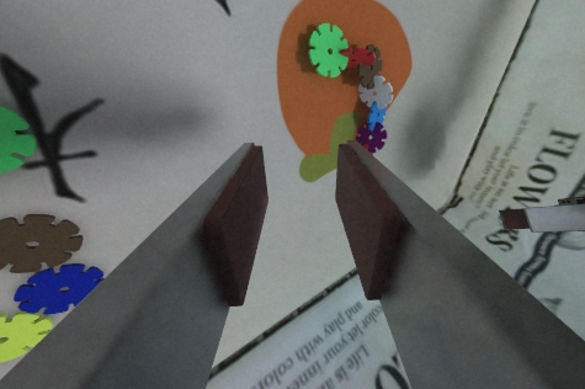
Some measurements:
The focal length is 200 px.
In the approach direction, what's the distance between the fingertips and the blue snowflake block @ column 49, row 287?
-> 8 mm
Looking at the image, is the brown snowflake block @ column 16, row 241 situated on the gripper's left or right?
A: left
B: right
-> A
How far do the fingertips need to slide left or right to match up with the blue snowflake block @ column 49, row 287?
A: 139 mm to the right
B: 139 mm to the left
-> B
Which way should you move, and how far in each direction, so you point directly at the green snowflake block @ column 1, row 124?
A: 120 mm to the right, 16 mm up
B: 120 mm to the left, 16 mm up
-> B
If you want to line up with the surface at column 64, row 275, is it a left or a right move?
A: right
B: left
-> B
how far is the surface at column 65, row 305 off the gripper centerline, left or right?
A: 140 mm to the right
B: 140 mm to the left
-> B
What's the image-vertical offset of the brown snowflake block @ column 16, row 241 from the gripper's line in the wrist camera?
A: 38 mm up
B: 38 mm down
-> B
